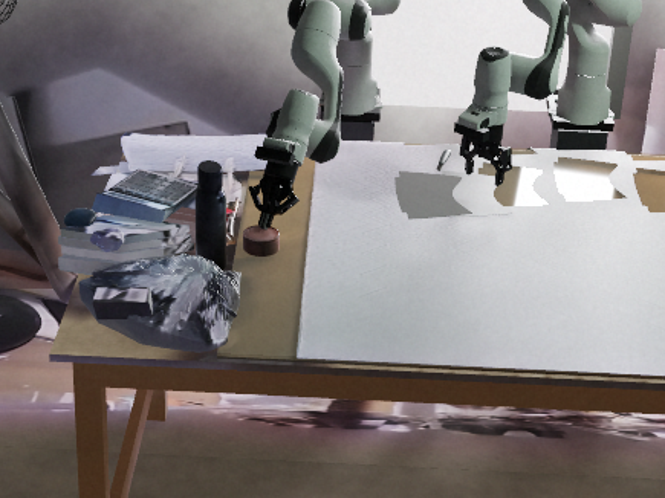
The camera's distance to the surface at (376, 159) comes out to 13.7 feet.
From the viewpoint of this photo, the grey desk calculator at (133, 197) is 12.0 feet away.
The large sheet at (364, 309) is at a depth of 11.3 feet.
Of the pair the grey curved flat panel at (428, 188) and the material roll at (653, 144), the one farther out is the material roll.
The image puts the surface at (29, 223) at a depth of 16.8 feet.
